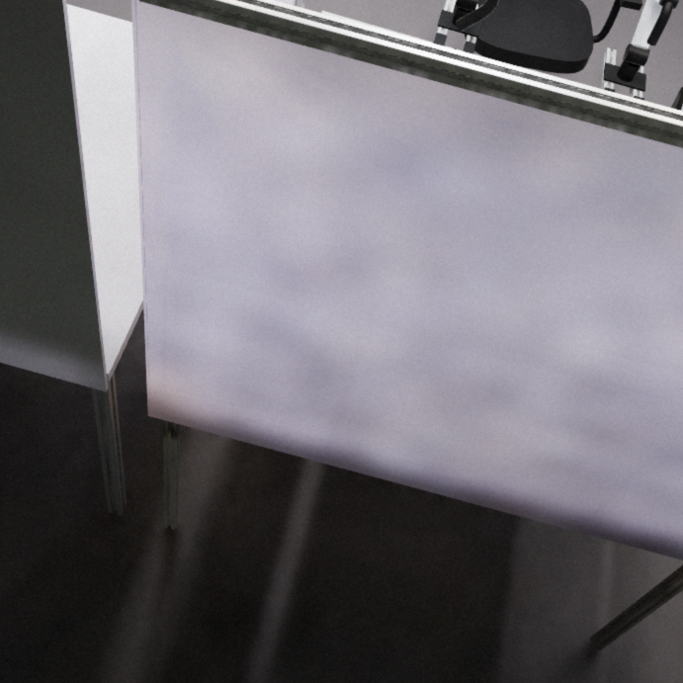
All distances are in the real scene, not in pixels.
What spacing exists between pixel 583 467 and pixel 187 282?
0.822 metres

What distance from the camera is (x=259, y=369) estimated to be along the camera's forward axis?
1653 millimetres

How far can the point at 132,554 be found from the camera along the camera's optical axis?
237.0 cm

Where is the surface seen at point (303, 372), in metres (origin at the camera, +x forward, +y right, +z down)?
(1.629, -0.070, 0.057)

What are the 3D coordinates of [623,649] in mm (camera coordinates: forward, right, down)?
(2436, 778, 851)

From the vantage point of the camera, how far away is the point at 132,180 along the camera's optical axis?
212.6 centimetres

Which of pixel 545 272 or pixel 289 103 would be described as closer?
pixel 289 103

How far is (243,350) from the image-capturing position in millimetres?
1615

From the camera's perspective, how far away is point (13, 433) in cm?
251.3

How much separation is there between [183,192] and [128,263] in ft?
2.315

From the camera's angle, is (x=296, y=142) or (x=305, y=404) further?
(x=305, y=404)

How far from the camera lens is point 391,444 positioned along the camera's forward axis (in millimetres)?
1765

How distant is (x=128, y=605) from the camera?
229.2cm

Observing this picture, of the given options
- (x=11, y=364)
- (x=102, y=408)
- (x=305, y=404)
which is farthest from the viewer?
(x=102, y=408)

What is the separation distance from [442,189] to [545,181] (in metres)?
0.139

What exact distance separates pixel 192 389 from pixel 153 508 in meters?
0.813

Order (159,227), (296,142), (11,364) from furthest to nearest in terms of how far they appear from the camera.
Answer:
1. (11,364)
2. (159,227)
3. (296,142)

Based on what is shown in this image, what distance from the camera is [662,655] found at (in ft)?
8.020

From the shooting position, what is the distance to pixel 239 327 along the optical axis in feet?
5.124

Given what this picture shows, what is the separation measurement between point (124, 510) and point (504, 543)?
42.88 inches

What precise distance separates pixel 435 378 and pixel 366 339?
148mm

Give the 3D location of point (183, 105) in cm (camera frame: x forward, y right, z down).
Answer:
(118.8, -21.4, -32.0)

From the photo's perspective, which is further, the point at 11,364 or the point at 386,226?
the point at 11,364
